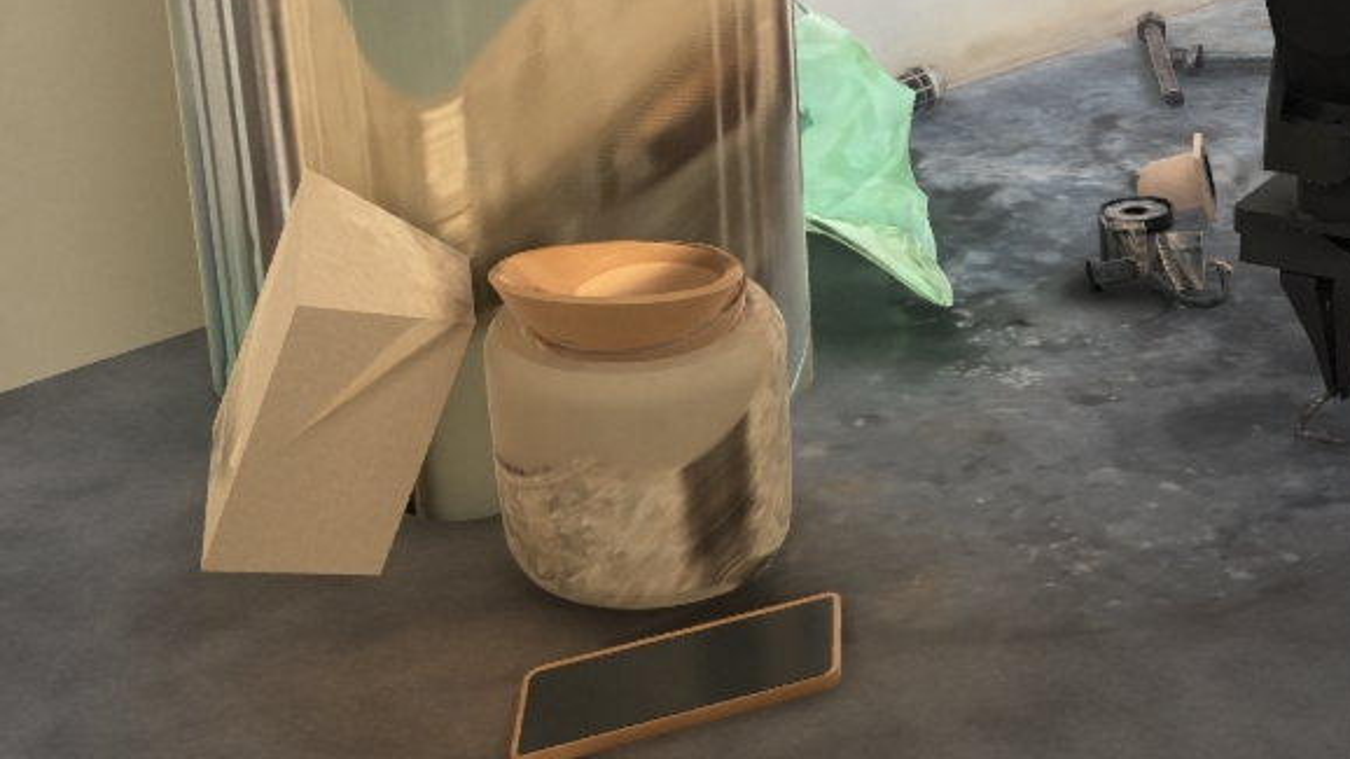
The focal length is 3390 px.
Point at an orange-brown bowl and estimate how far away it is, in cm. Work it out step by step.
Pixel: (596, 318)
Edges: (499, 295), (728, 295)
Span in pixels = 728 - 499 = 229 px
True span ≈ 10.4 cm
Depth = focal length × true span / span in pixels = 3390 × 10.4 / 229 = 154.0 cm
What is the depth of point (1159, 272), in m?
1.882
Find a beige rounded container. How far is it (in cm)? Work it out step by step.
Pixel: (694, 461)
Edges: (495, 465), (791, 433)
Span in pixels = √((791 - 495)² + (465 - 433)²) = 298 px
True span ≈ 13.9 cm
Depth = focal length × true span / span in pixels = 3390 × 13.9 / 298 = 158.1 cm
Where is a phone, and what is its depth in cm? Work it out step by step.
Pixel: (568, 715)
Edges: (516, 722), (840, 639)
Span in pixels = √((840 - 516)² + (722 - 639)²) = 334 px
True span ≈ 15.3 cm
Depth = focal length × true span / span in pixels = 3390 × 15.3 / 334 = 155.3 cm
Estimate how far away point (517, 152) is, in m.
1.623
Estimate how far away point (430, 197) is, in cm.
160.4
